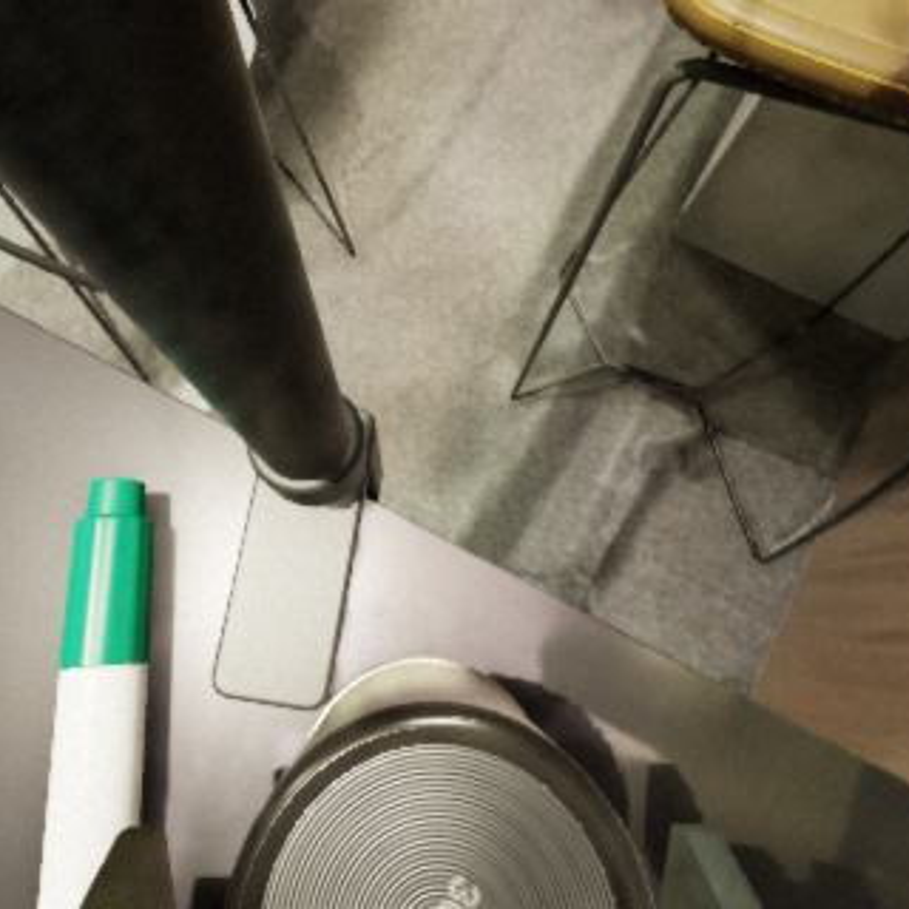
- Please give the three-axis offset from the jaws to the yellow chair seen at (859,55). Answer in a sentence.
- To bring the fingertips to the yellow chair seen at (859,55), the gripper must move 0.214 m to the right, 0.202 m up and 0.236 m forward.
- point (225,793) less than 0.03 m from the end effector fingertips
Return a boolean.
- false
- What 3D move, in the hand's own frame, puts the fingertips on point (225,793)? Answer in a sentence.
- Using the gripper's own axes, the move from the fingertips to point (225,793) is 0.045 m to the left, 0.023 m down and 0.029 m forward.
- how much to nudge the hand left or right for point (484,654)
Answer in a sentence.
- Measured left/right from the fingertips, point (484,654) sits 0.018 m to the right.
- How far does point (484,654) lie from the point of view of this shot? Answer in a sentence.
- The distance from the camera to point (484,654) comes out to 0.148 m.
